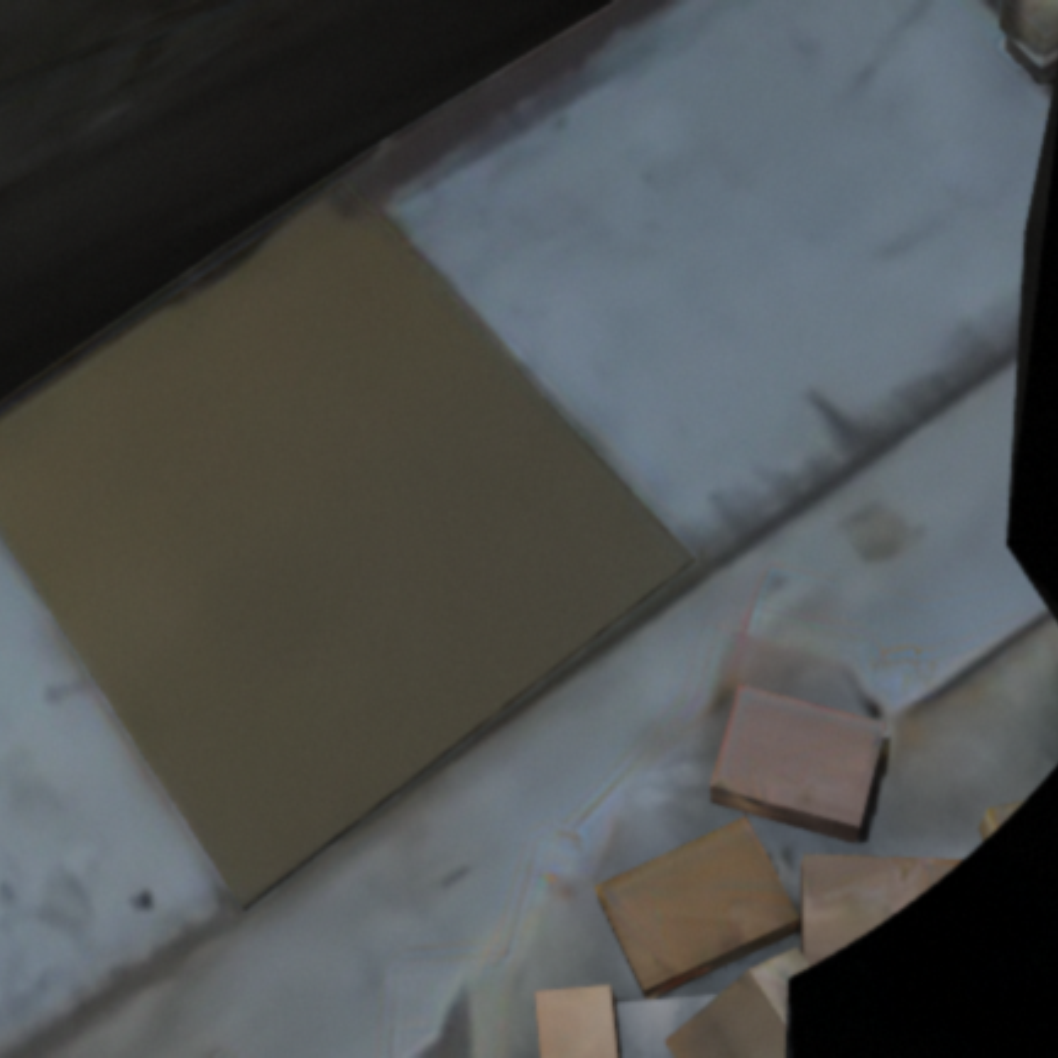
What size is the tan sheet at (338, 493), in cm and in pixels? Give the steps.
Real size: about 12.1 cm
Edge pixels: (95, 682), (509, 361)
Apparent size = sqrt((509 - 95)^2 + (682 - 361)^2) = 524 px
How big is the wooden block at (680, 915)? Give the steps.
Real size: about 3.4 cm
Edge pixels: (620, 944), (776, 871)
Apparent size = sqrt((776 - 620)^2 + (944 - 871)^2) = 172 px
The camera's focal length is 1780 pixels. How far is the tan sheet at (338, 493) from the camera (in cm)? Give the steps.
Depth = focal length * real size / apparent size = 1780 * 12.1 / 524 = 41.1 cm
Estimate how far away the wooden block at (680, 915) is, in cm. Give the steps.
Depth = focal length * real size / apparent size = 1780 * 3.4 / 172 = 35.2 cm
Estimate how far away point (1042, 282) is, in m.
0.02
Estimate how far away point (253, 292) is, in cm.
43.6
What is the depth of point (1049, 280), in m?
0.02
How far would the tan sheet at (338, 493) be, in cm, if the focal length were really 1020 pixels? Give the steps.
Depth = focal length * real size / apparent size = 1020 * 12.1 / 524 = 23.6 cm
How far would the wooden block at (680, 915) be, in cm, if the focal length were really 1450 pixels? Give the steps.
Depth = focal length * real size / apparent size = 1450 * 3.4 / 172 = 28.7 cm
